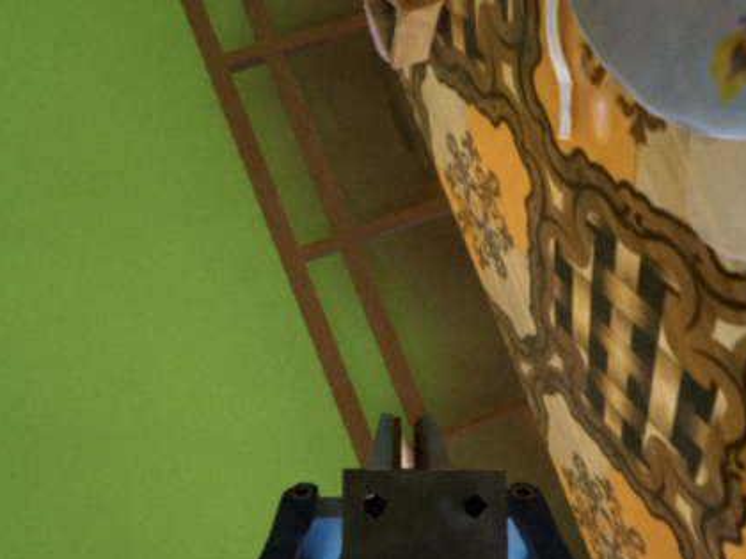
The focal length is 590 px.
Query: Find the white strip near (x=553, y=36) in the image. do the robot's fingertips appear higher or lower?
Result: lower
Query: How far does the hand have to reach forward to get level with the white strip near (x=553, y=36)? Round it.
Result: 0.18m
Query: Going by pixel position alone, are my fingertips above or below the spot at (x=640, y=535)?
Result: above
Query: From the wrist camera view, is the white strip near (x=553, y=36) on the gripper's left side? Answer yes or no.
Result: no
